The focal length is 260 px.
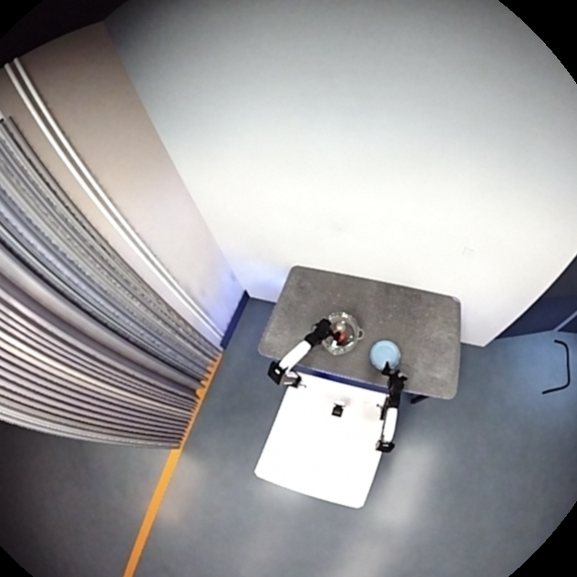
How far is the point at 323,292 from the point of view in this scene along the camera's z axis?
1.879 meters

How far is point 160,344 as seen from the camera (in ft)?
5.532

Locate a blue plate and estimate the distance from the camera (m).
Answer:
[392,353], 1.536 m

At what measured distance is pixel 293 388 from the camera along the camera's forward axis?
1523mm

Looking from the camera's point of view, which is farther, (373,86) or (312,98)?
(312,98)

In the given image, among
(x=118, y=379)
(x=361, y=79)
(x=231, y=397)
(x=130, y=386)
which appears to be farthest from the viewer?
(x=231, y=397)

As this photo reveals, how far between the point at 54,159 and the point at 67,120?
0.676 ft

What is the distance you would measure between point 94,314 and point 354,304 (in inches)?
66.51

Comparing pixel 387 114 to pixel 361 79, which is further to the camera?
pixel 387 114

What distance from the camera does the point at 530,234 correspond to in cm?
96.4

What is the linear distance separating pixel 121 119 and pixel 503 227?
2.180 metres

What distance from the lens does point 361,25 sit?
1.812 feet

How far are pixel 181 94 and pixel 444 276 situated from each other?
77.27 inches

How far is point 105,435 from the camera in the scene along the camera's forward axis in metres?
1.177

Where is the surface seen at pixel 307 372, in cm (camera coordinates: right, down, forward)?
(18.6, 78.6, 231.0)

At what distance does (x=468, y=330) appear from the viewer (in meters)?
1.956

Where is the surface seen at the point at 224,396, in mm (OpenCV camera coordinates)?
(-615, 1056, 2295)

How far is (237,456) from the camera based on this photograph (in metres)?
1.950
